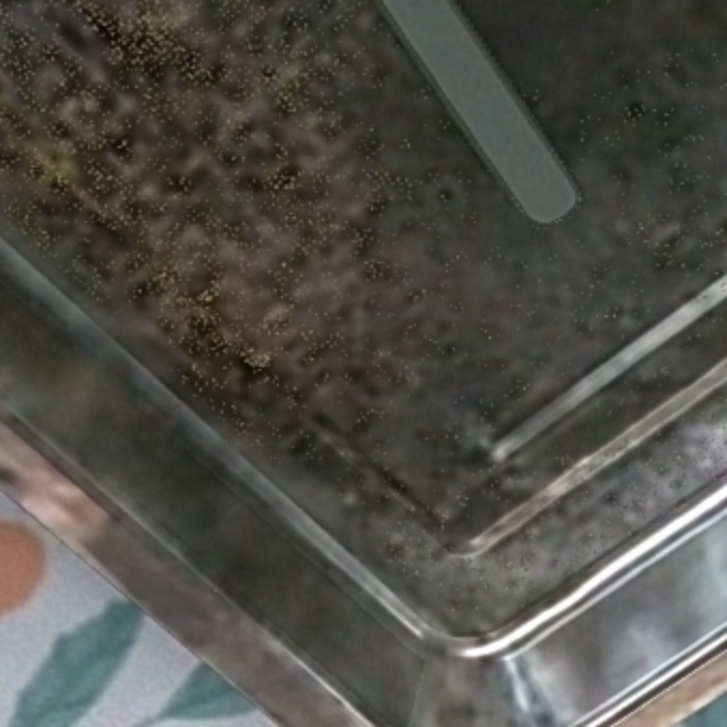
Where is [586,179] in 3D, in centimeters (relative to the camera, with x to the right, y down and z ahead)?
(3.5, -2.9, 28.1)

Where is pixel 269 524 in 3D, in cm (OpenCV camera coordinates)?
(-1.6, 2.8, 30.6)

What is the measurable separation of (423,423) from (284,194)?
4.8 cm

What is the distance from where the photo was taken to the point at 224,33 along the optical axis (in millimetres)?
264

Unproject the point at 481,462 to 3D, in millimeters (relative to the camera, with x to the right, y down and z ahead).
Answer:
(20, 17, 305)

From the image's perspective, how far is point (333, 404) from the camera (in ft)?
0.974

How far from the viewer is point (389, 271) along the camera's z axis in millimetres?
286

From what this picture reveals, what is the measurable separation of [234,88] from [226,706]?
0.124m

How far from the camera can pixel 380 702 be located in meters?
0.314

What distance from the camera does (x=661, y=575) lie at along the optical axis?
316 millimetres

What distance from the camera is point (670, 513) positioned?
31.5 centimetres

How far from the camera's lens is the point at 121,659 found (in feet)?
1.065

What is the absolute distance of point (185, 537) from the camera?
11.50 inches

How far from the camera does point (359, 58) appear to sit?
0.877 feet
